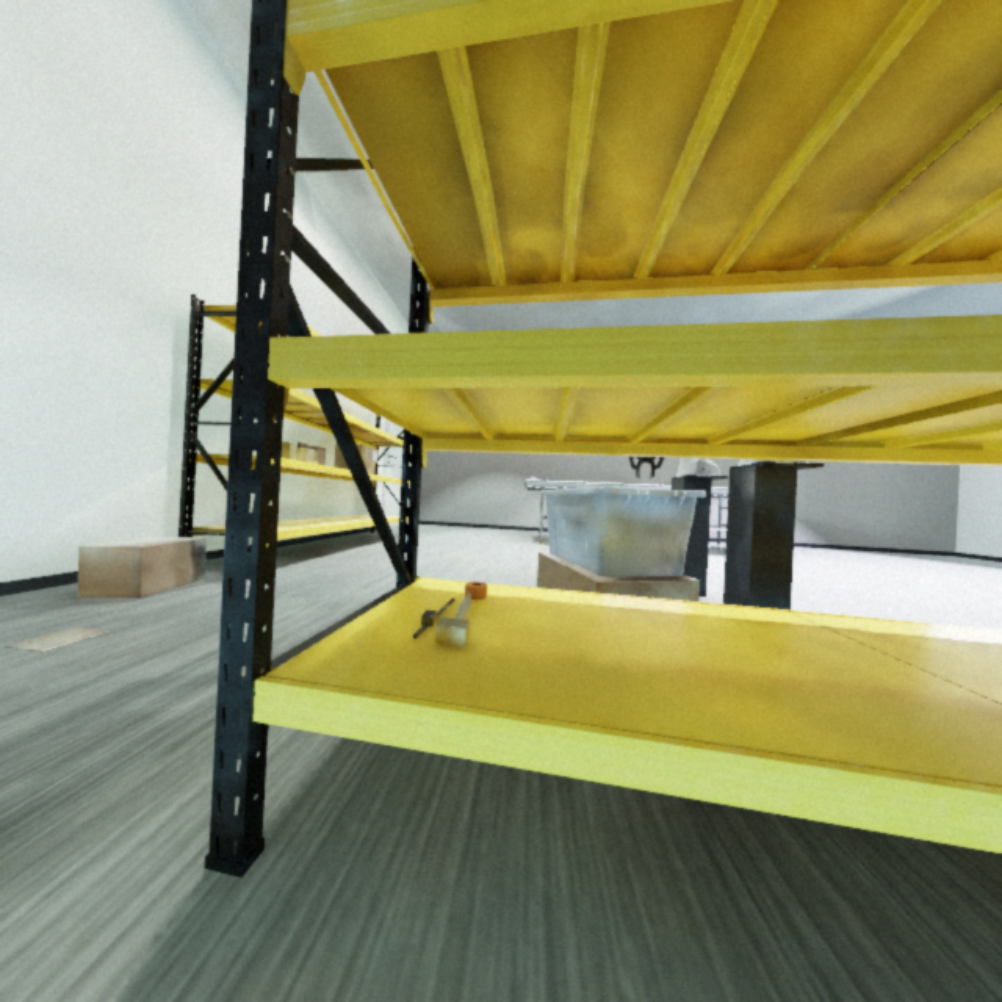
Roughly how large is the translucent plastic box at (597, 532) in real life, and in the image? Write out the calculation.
Actual size ≈ 57.0 cm
Edge pixels: (547, 532), (690, 532)
Apparent size = 690 − 547 = 143 px
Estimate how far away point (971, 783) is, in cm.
25.7
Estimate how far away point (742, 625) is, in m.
0.59
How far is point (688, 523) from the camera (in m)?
1.06
